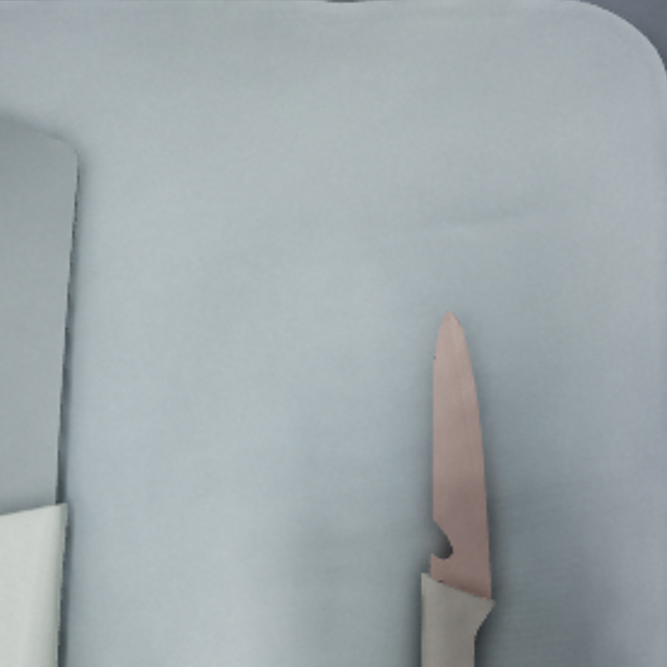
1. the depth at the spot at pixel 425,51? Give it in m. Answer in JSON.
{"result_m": 0.393}
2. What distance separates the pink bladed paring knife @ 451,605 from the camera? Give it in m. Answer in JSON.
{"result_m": 0.365}
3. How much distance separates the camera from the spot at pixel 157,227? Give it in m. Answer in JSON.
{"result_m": 0.384}
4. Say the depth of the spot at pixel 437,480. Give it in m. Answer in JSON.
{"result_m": 0.374}
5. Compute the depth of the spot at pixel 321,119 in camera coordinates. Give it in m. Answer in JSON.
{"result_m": 0.389}
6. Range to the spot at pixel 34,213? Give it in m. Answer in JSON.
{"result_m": 0.378}
